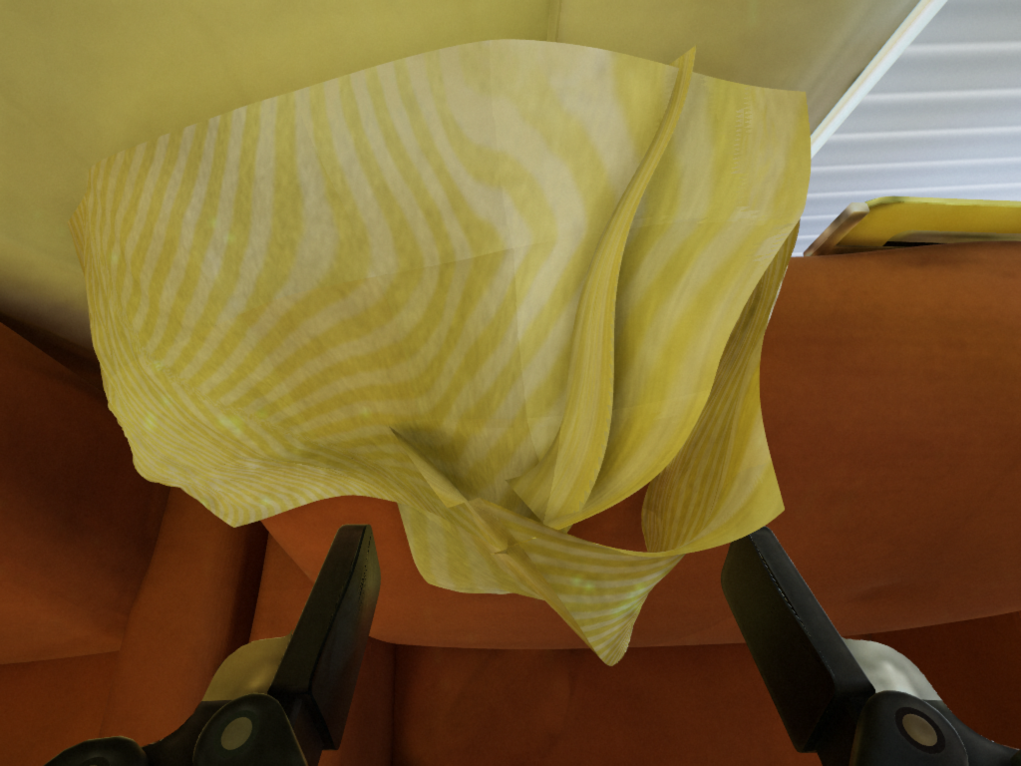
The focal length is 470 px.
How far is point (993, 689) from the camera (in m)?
0.418
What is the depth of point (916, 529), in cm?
25.1
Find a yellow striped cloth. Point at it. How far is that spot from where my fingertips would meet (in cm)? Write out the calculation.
Where the fingertips would meet: pixel (547, 511), depth ≈ 12.5 cm
Yellow striped cloth: pixel (413, 292), depth ≈ 13.3 cm
Forward = object depth - fingertip depth = 13.3 - 12.5 = 0.8 cm
Right of the fingertips ≈ -3.8 cm
Down from the fingertips ≈ -6.0 cm
Total distance = sqrt(forward^2 + right^2 + down^2) = sqrt(0.8^2 + (-3.8)^2 + (-6.0)^2) = 7.1 cm
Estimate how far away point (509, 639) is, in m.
0.366
